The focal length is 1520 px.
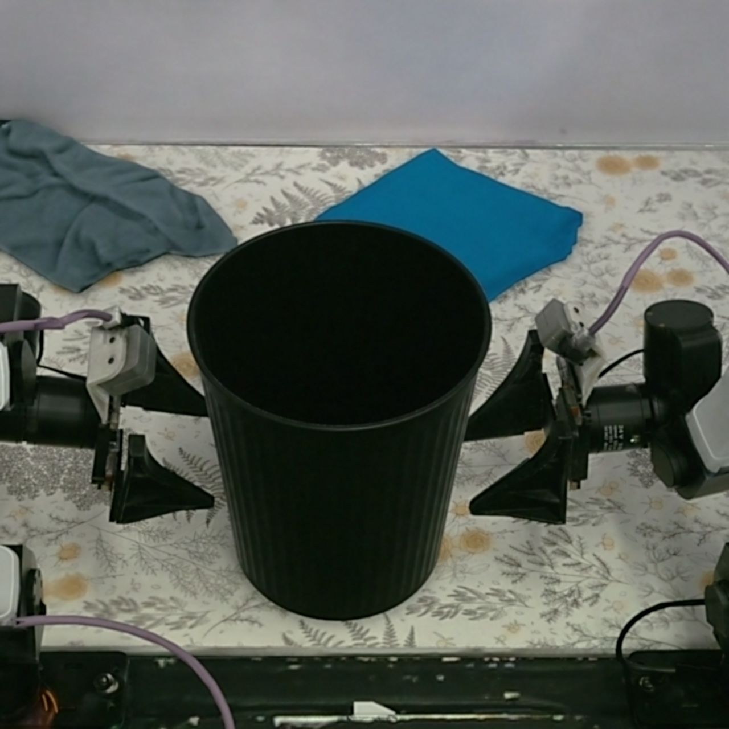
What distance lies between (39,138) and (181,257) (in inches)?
10.13

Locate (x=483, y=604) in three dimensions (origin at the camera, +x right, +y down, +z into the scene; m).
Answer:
(0.104, 0.209, 1.320)

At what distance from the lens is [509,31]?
5.629 ft

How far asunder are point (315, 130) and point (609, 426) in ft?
2.29

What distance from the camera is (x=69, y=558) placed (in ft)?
4.42

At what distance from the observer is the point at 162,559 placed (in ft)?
4.42

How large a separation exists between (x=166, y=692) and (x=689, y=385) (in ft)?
1.63

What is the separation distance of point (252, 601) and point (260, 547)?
82mm

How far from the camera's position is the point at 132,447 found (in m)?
1.15

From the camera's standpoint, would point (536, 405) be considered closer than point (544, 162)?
Yes

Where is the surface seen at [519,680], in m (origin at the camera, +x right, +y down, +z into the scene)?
(0.130, 0.264, 1.266)

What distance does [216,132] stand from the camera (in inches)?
71.25

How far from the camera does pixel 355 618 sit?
130.2 cm

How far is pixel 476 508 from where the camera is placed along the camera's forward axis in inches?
49.80

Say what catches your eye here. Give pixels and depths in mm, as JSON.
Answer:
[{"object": "black trash bin", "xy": [361, 445], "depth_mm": 1114}, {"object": "grey blue crumpled cloth", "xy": [130, 207], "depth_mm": 1672}]

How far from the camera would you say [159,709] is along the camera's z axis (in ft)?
4.07

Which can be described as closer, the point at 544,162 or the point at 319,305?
the point at 319,305

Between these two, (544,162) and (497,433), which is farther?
(544,162)
